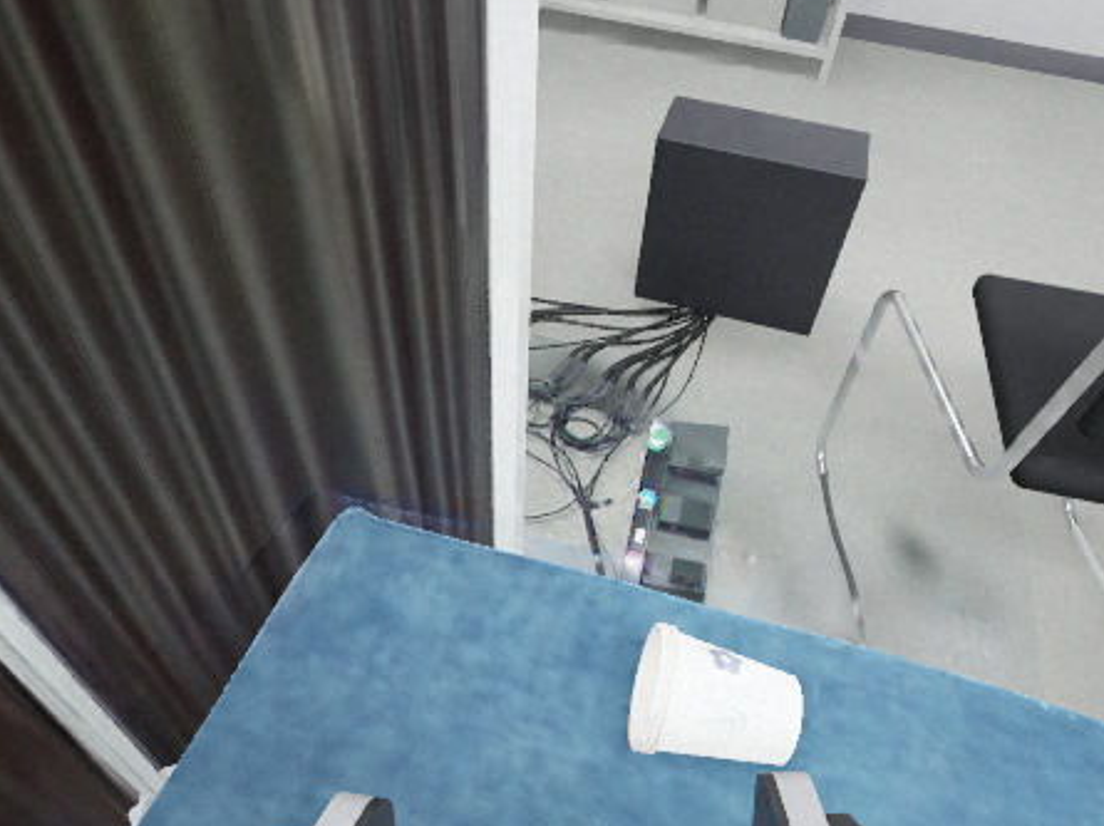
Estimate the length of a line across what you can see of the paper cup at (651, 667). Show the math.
Physical span: about 7.3 cm
Edges: (635, 751), (661, 622)
Span in pixels = sqrt((661 - 635)^2 + (751 - 622)^2) = 132 px
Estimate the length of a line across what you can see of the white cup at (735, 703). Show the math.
Physical span: about 7.9 cm
Edges: (670, 691), (801, 717)
Span in pixels = sqrt((801 - 670)^2 + (717 - 691)^2) = 134 px
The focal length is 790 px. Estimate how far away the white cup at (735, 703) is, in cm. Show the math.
Distance from the camera = focal length * physical span / span in pixels = 790 * 7.9 / 134 = 46.6 cm
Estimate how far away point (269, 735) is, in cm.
47.5
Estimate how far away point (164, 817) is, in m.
0.442
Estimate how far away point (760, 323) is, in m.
1.876
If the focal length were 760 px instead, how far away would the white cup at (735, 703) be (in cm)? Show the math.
Distance from the camera = focal length * physical span / span in pixels = 760 * 7.9 / 134 = 44.8 cm
